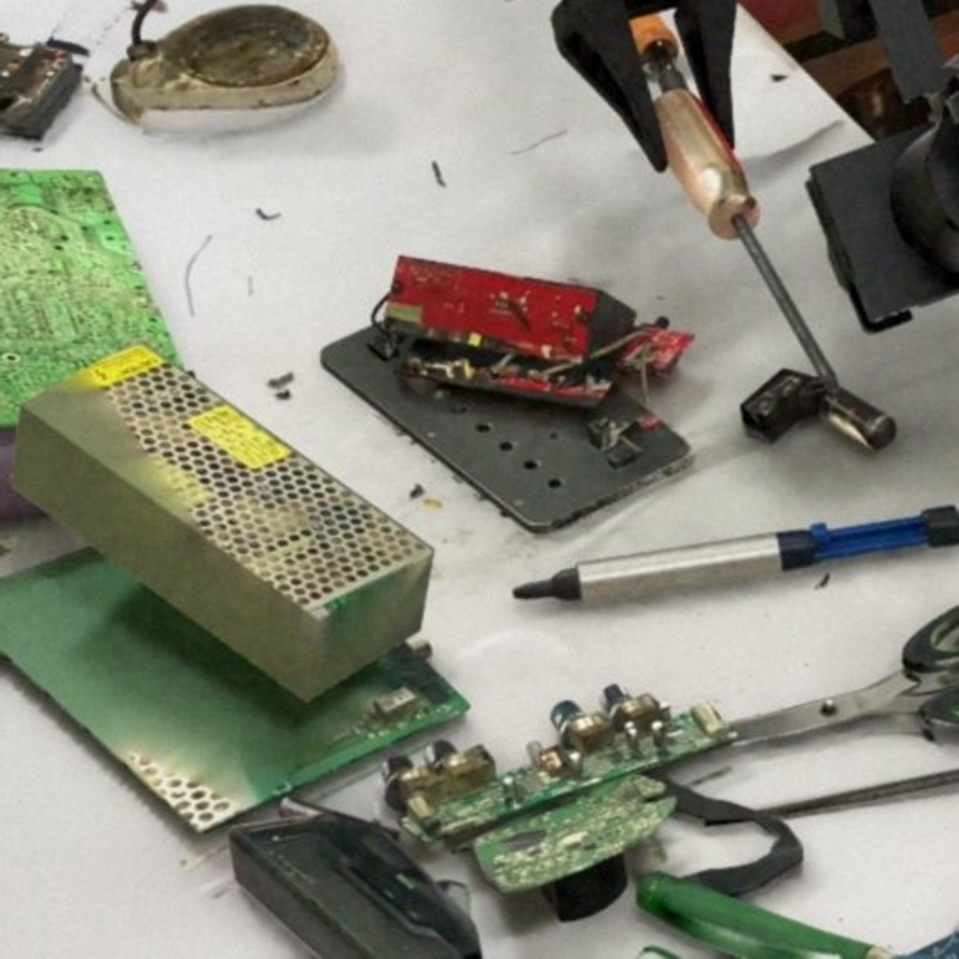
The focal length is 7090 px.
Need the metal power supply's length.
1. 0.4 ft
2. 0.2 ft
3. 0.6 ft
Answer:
3
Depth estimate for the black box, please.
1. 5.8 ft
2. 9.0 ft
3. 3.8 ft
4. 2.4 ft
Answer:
2
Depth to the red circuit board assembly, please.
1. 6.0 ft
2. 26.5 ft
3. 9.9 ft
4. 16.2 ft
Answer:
3
